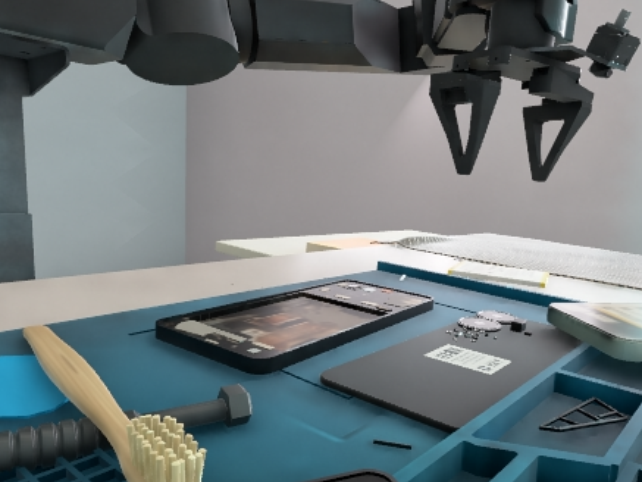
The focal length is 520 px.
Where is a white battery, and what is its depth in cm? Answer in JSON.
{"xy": [503, 277], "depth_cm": 47.5}
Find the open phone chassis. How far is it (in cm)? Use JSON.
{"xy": [251, 347], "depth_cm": 23.0}
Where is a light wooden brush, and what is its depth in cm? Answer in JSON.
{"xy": [171, 478], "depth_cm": 10.6}
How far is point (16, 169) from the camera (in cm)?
55.5
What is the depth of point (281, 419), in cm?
17.9
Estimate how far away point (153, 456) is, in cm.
10.6
